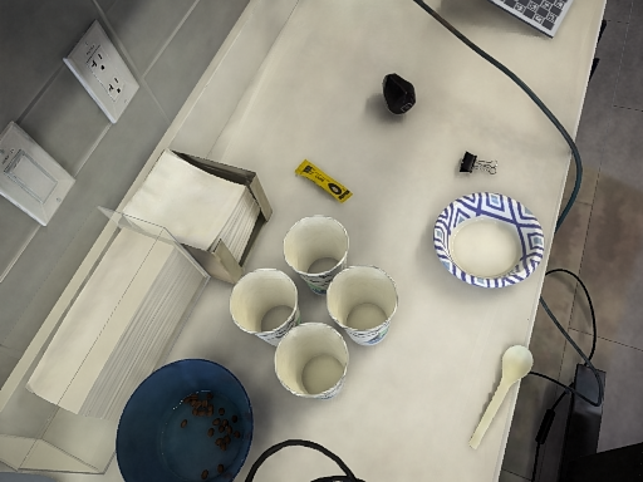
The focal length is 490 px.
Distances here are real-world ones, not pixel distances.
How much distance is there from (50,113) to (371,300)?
18.54 inches

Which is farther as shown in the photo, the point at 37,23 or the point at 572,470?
the point at 572,470

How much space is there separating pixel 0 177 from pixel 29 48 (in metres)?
0.144

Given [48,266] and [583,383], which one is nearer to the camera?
[48,266]

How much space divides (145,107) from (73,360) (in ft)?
1.211

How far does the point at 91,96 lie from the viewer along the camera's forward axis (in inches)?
24.57

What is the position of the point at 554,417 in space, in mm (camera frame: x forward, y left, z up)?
(1385, -661, -501)

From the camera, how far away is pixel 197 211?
72.8 cm

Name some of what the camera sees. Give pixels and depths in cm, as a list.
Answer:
- blue bowl [158,403]: 66.0 cm
- patterned paper dish [471,222]: 74.7 cm
- napkin holder [222,256]: 68.7 cm
- paper cup [320,353]: 67.3 cm

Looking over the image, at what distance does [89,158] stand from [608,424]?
1.453 m

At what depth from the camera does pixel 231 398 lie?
2.188ft

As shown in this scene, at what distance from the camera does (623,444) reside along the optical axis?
1330 millimetres

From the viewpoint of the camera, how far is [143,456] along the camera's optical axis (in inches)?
24.70

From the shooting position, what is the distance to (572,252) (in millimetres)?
1597

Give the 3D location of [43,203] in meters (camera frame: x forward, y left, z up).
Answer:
(0.592, 0.338, 0.045)

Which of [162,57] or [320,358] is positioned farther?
[162,57]

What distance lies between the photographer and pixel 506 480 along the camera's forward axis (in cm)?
133.1

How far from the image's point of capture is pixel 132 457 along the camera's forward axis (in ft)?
2.011
